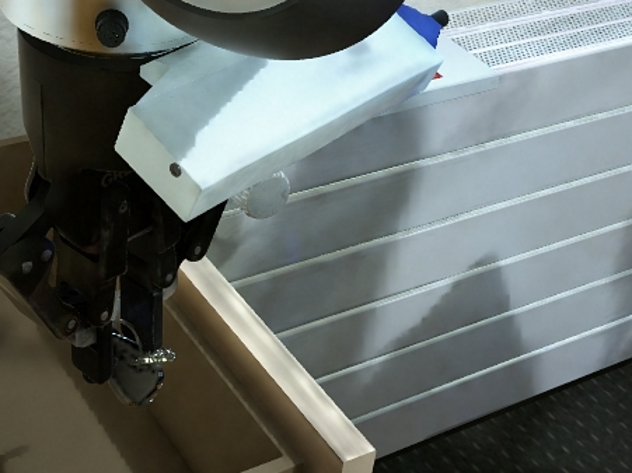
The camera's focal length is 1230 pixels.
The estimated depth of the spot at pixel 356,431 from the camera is 23 inches.
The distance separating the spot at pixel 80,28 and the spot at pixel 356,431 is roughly 10 inches.
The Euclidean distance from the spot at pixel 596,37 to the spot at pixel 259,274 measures 15 inches.
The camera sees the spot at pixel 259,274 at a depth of 40 inches.
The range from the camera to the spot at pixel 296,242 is 40 inches.
